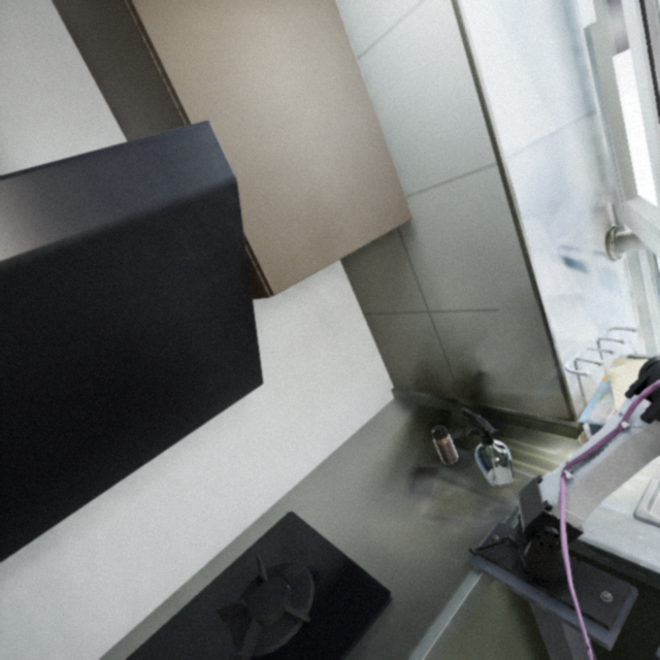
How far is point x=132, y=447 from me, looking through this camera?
80.9 centimeters.
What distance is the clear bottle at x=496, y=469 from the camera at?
83.1 centimeters.
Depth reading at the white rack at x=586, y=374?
74.9 centimeters.
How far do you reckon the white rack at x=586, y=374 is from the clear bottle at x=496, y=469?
25.9 centimeters.
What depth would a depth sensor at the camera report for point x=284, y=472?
114.4 centimeters.
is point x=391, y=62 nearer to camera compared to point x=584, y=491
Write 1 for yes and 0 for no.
0
